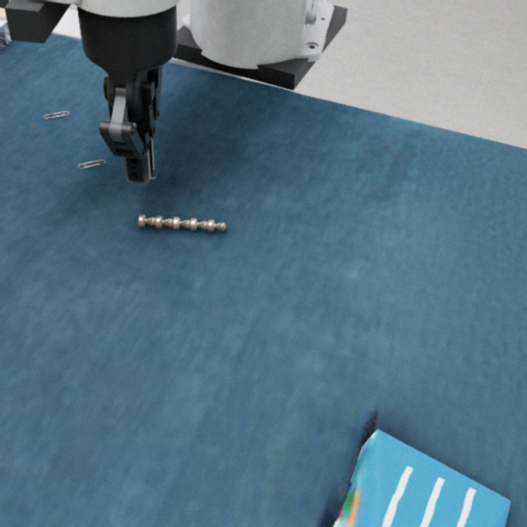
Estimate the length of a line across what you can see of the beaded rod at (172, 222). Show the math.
Real size: about 8.0 cm
Edge pixels: (138, 220), (225, 226)
Size in the image = sqrt((225 - 138)^2 + (226 - 220)^2) = 87 px
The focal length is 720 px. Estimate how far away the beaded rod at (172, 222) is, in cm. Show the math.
Distance from the camera = focal length * real size / size in the image = 720 * 8.0 / 87 = 66.2 cm
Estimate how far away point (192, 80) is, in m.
0.866
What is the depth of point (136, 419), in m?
0.523
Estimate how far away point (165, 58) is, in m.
0.563
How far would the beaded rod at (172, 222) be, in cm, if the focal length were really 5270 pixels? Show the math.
Distance from the camera = focal length * real size / size in the image = 5270 * 8.0 / 87 = 484.6 cm
